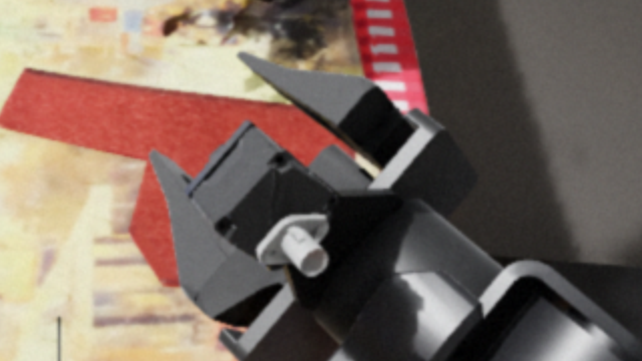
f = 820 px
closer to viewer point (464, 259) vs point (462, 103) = Point (464, 259).
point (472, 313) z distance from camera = 9.6 inches.
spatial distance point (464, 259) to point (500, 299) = 0.8 inches.
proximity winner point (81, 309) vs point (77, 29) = Point (81, 309).
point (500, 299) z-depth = 9.8 inches.
